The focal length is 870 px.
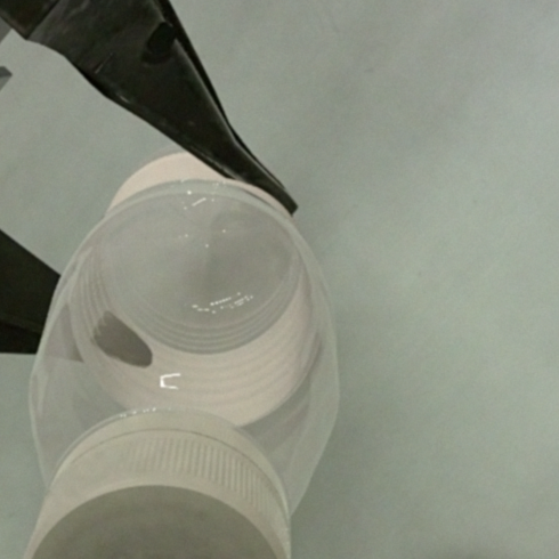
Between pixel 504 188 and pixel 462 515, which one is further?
pixel 504 188

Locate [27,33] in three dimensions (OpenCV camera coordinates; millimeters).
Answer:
(-40, -39, 139)

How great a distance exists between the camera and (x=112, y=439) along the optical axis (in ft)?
0.345

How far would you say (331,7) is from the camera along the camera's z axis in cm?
38.3

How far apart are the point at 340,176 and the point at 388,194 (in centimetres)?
2.3

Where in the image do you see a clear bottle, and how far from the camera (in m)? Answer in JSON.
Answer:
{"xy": [175, 327], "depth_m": 0.130}

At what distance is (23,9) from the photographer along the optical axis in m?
0.138

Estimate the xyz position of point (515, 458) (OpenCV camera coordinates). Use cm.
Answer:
(7.7, 5.9, 28.3)

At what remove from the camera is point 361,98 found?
359 mm

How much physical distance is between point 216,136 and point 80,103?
0.821 ft

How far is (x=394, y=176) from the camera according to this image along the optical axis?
340 mm

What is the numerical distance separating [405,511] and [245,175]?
13.9 cm

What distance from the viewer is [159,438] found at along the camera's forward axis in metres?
0.104

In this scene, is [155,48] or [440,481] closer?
[155,48]

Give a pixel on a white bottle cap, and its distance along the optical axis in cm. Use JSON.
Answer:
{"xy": [152, 505], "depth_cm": 9.5}

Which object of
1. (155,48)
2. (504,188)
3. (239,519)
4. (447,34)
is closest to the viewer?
(239,519)

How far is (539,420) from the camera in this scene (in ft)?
0.932

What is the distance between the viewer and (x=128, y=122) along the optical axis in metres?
0.414
